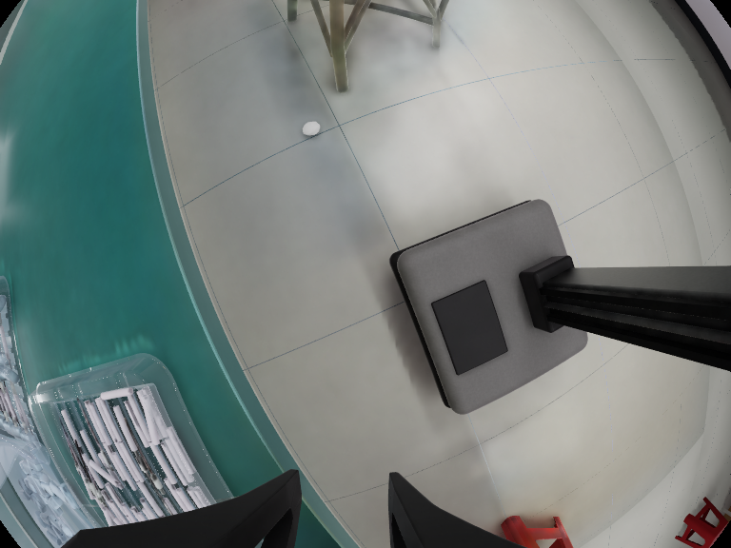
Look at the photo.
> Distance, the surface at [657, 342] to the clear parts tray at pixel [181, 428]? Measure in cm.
56.0 cm.
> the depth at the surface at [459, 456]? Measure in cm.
91.7 cm.
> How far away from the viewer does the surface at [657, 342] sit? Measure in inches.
11.4 in.
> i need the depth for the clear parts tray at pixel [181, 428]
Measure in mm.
152 mm.
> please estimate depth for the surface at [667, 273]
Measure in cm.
30.4 cm.
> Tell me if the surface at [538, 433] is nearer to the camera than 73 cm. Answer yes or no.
No.
